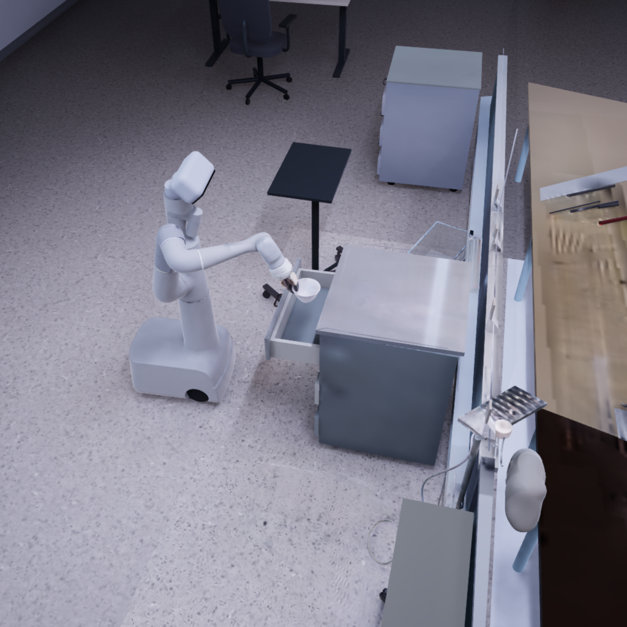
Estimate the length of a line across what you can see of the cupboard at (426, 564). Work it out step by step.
Physical size ≈ 24.8 cm
Endpoints: (391, 562), (469, 568)
Size in the image = √((469 - 391)² + (568 - 562)²) = 78 px
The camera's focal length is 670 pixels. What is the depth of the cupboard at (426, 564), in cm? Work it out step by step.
Depth = focal length · physical size / size in the image = 670 · 24.8 / 78 = 213.0 cm
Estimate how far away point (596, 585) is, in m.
2.16
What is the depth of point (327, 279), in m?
3.34
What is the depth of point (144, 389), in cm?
360.7
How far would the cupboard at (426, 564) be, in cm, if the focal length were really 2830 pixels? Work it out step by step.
Depth = focal length · physical size / size in the image = 2830 · 24.8 / 78 = 899.8 cm
